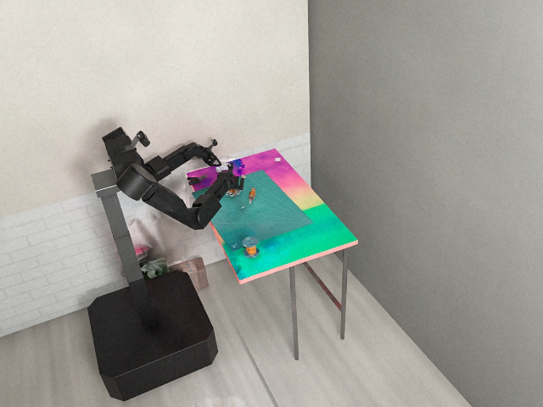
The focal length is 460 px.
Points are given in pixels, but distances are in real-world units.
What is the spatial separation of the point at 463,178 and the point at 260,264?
37.03 inches

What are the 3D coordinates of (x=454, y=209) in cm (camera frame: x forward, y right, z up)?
(199.6, 78.6, -2.7)

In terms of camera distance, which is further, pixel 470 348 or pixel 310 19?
pixel 310 19

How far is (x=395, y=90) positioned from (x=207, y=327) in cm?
155.1

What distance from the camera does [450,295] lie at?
2.197 m

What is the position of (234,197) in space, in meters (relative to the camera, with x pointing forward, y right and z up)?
(2.541, -0.202, 0.030)

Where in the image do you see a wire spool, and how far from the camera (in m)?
[252, 242], 2.123 m

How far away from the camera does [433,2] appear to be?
1.757m

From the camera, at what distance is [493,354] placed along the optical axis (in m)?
2.045

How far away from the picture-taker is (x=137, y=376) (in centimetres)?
236.3

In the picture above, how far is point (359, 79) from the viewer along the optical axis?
2358mm

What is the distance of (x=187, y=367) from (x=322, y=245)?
3.352ft

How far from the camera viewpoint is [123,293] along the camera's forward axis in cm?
276.0

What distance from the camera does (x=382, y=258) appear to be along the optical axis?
2688 mm

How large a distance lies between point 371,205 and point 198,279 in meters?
1.220

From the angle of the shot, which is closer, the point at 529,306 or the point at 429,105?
the point at 529,306

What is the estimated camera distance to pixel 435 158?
2.008m

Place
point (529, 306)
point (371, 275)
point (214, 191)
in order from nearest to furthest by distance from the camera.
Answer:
1. point (529, 306)
2. point (214, 191)
3. point (371, 275)
